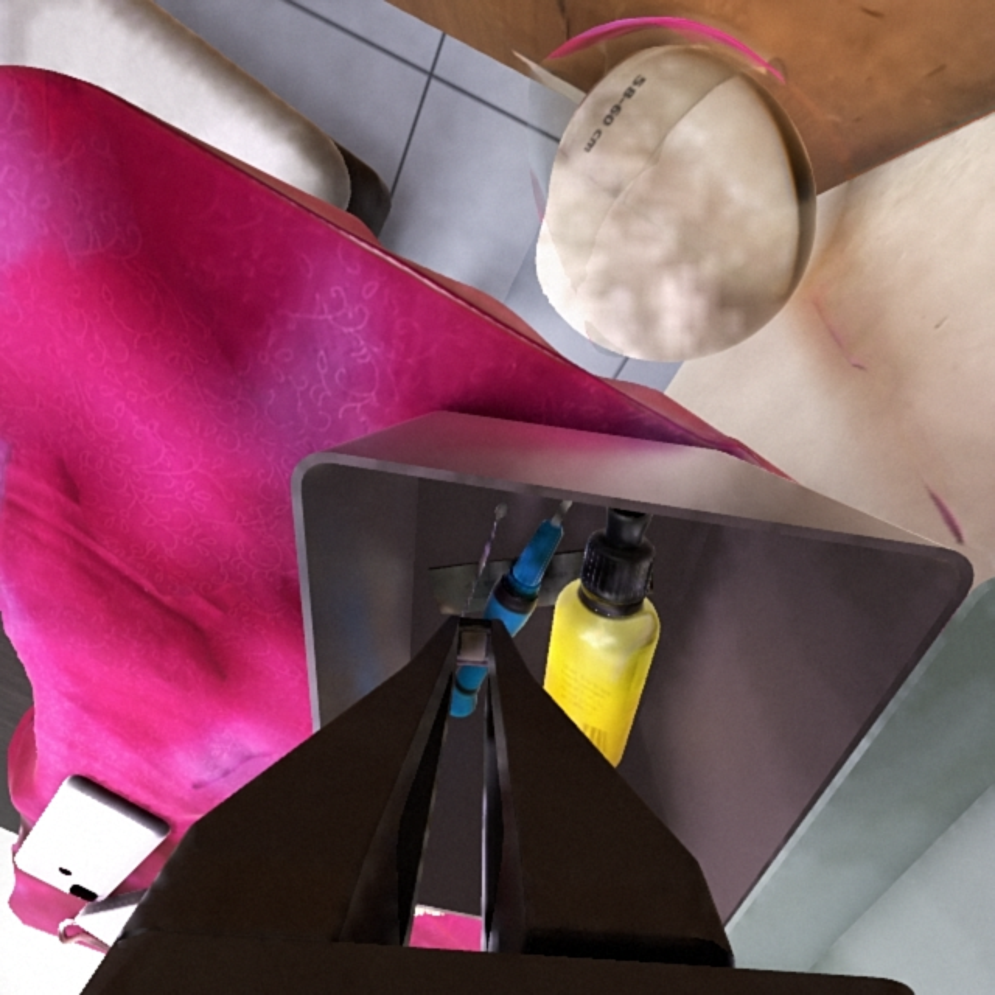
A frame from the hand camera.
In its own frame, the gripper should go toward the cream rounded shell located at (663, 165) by 11.4 centimeters right and 19.4 centimeters up.
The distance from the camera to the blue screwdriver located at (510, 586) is 13.1 centimeters.
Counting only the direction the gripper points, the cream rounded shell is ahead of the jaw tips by 22.8 centimeters.
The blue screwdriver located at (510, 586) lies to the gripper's right.
